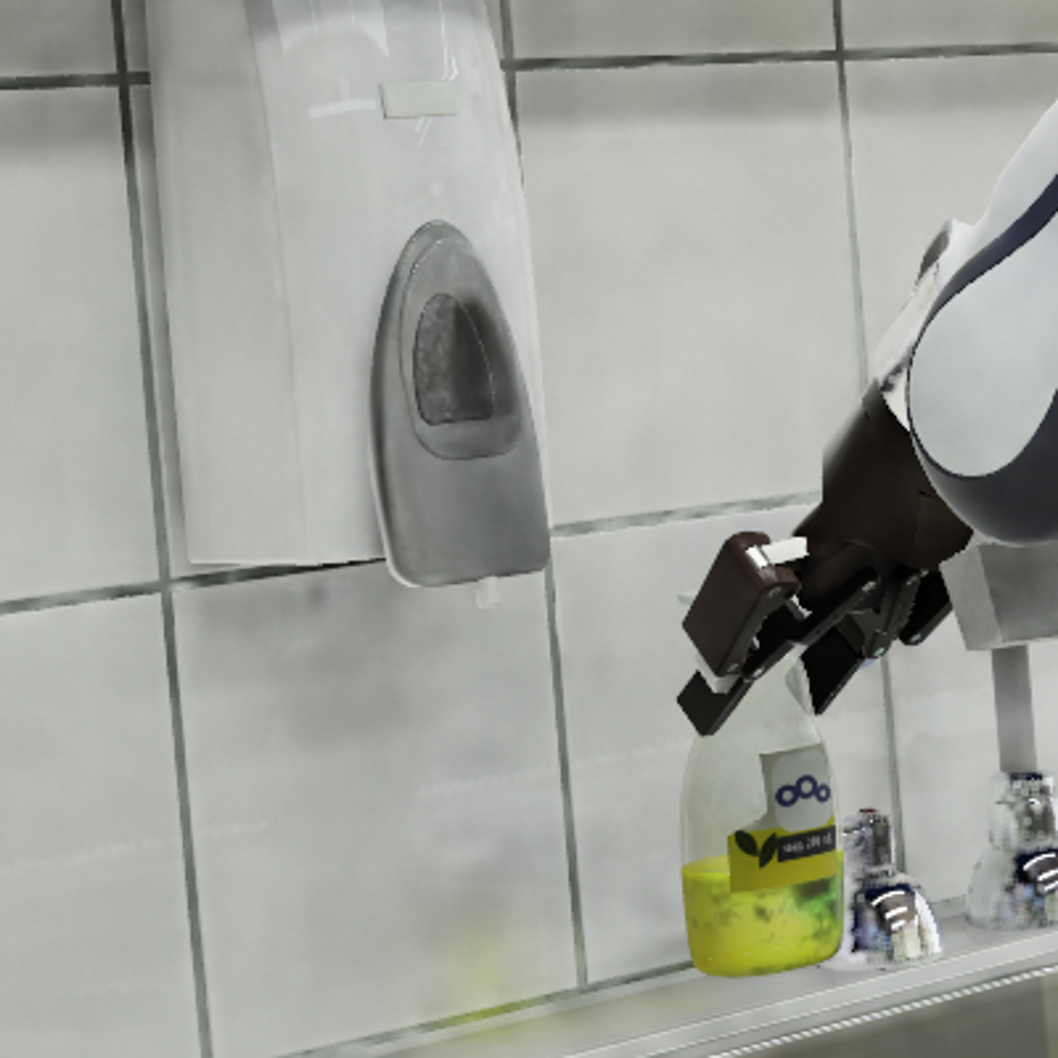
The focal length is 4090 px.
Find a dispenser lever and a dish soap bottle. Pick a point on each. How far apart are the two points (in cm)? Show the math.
Dispenser lever: pixel (427, 416), depth ≈ 158.0 cm
Dish soap bottle: pixel (739, 929), depth ≈ 163.4 cm
Offset in the image plane ≈ 23.8 cm
Depth offset = 163.4 − 158.0 = 5.4 cm
Total distance = √(offset in the image plane² + depth offset²) = √(23.8² + 5.4²) = 24.4 cm
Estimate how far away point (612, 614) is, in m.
1.793
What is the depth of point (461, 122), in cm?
161.5
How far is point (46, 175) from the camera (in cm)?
159.3
